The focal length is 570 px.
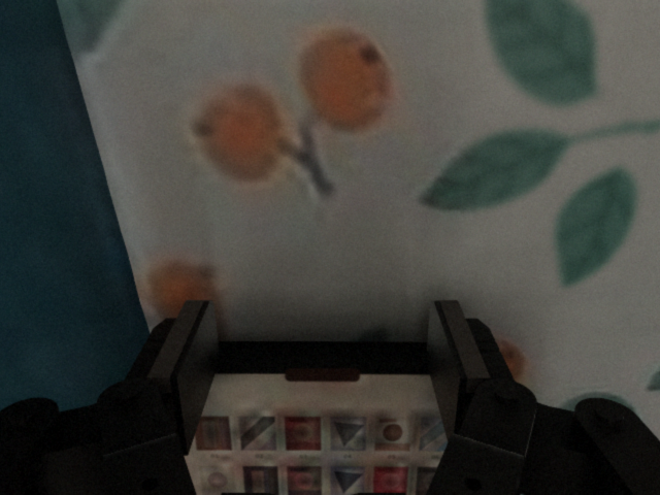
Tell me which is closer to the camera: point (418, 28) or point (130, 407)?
point (130, 407)

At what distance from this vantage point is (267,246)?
16.1 cm

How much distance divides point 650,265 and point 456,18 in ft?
0.293

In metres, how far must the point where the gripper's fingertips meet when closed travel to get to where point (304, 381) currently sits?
0.015

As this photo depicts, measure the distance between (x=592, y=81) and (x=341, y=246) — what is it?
0.077 meters

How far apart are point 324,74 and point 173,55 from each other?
0.122ft

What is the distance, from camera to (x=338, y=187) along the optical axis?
0.153m

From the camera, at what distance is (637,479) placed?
0.095 m

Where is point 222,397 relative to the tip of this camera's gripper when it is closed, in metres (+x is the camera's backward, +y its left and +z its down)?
(-0.003, 0.029, 0.019)

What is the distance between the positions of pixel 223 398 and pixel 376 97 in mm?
94

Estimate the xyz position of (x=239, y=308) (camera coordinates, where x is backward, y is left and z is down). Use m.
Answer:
(-0.170, 0.027, 0.018)

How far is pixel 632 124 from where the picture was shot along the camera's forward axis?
0.144 m

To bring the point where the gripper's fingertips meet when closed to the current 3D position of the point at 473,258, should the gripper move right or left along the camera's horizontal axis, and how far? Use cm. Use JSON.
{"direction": "right", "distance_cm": 4.3}

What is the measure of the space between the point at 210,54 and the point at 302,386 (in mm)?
92

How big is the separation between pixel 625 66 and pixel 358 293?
91 mm

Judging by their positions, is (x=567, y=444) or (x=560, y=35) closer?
(x=567, y=444)

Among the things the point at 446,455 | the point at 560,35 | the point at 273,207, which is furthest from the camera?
the point at 273,207

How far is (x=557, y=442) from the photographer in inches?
4.31

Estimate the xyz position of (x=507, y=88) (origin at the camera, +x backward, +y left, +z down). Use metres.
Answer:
(-0.140, -0.044, -0.040)

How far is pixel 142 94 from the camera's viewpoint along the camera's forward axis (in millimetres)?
144

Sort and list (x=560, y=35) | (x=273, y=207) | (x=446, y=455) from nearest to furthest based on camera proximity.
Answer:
(x=446, y=455) → (x=560, y=35) → (x=273, y=207)

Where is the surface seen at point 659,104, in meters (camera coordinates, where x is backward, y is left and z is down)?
(-0.142, -0.083, -0.036)

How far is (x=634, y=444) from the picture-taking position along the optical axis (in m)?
0.102

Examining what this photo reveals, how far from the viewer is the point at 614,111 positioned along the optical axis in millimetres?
142

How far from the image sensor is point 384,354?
6.57 inches

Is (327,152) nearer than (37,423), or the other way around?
(37,423)

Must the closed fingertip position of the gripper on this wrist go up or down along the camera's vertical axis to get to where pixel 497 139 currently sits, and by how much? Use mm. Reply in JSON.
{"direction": "up", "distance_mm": 51}
